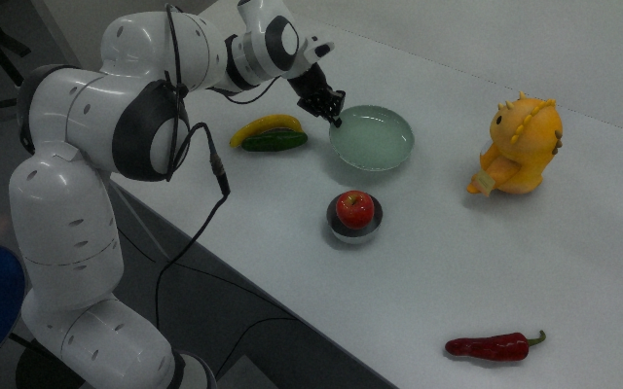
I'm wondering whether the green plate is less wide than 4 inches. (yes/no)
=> No
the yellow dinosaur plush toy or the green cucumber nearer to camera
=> Should be the yellow dinosaur plush toy.
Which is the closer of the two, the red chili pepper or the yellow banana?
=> The red chili pepper, I think.
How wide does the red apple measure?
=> My estimate is 3.1 inches.
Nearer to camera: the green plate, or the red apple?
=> The red apple, it seems.
